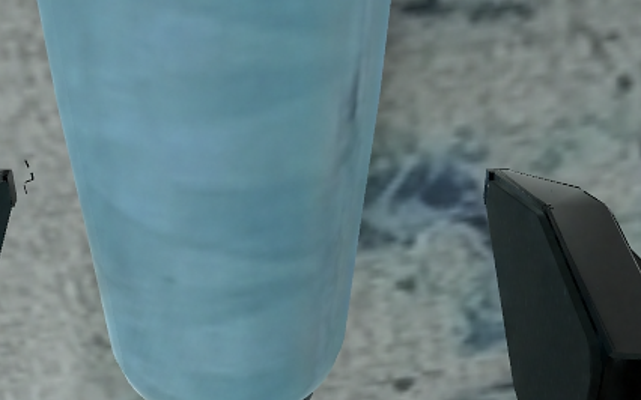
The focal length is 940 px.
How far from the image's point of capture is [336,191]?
0.415 feet

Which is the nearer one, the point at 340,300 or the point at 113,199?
the point at 113,199

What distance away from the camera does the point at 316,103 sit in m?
0.12

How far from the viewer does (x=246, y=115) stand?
11.1cm

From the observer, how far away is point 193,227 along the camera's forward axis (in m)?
0.12

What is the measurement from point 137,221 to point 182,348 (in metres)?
0.02

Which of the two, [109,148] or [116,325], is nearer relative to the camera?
[109,148]

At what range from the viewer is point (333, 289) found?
0.455 feet

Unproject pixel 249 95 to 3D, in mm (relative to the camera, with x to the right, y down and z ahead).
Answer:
(-8, -12, 110)

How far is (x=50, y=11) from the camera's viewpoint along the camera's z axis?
0.11 metres

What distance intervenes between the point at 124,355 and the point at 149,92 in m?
0.05

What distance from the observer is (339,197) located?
128mm

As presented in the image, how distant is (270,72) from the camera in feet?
0.36

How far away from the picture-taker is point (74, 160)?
0.416 ft

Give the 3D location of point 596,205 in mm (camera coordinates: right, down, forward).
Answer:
(32, 1, 109)

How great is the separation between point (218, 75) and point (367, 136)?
2.9cm

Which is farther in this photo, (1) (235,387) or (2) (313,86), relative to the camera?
(1) (235,387)

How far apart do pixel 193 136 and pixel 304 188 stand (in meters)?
0.02

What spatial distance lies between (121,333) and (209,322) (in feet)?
0.06

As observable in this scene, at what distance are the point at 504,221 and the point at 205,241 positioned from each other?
0.131 feet

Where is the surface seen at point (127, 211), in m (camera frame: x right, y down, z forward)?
(-0.025, 0.001, 0.122)
